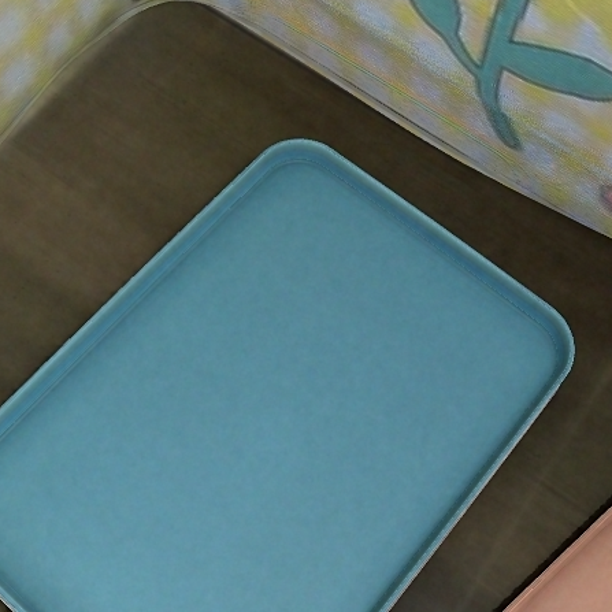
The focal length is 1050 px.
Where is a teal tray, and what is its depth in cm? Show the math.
Position in the image: (303, 371)
Opposite edges: (117, 292), (407, 582)
Span in the image = √((407 − 117)² + (582 − 292)²) = 410 px
Real span ≈ 21.9 cm
Distance from the camera = focal length × real span / span in the image = 1050 × 21.9 / 410 = 56.1 cm
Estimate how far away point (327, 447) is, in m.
0.560
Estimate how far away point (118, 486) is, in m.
0.547
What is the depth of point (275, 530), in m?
0.540
